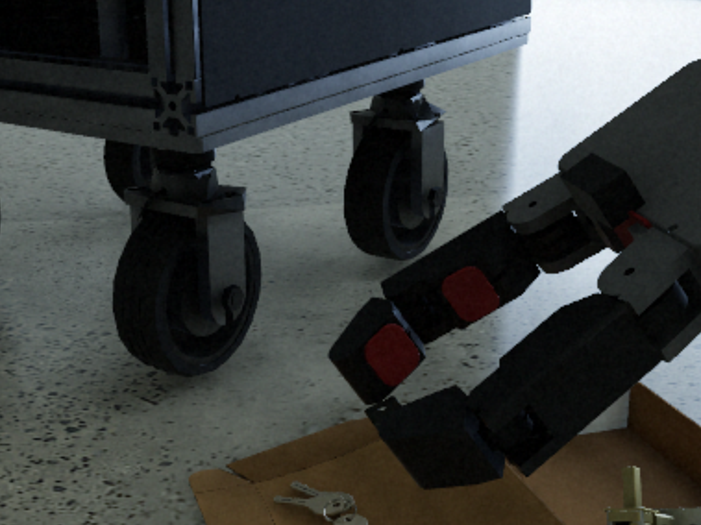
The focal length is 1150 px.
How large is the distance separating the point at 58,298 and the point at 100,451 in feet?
1.043

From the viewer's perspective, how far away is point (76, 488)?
76.7 cm

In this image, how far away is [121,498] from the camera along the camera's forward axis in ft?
2.484

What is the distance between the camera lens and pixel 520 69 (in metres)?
2.240

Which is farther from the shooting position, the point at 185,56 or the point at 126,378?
the point at 126,378

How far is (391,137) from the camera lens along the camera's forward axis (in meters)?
1.126

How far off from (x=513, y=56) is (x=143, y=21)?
4.869 feet

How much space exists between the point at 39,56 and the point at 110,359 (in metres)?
0.272

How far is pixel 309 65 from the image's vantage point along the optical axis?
0.829m

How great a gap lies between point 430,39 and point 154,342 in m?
0.348

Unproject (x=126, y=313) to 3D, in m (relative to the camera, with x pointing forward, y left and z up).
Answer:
(0.860, 0.170, -0.038)

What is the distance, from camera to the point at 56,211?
4.496 feet

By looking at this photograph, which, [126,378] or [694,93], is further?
[126,378]

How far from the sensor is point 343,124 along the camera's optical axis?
1.805m

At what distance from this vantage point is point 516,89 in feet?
6.732

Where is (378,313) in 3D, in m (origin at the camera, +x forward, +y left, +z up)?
(0.710, -0.016, -0.031)

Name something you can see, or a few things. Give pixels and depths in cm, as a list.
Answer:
- silver keys (328, 500): 73.3 cm
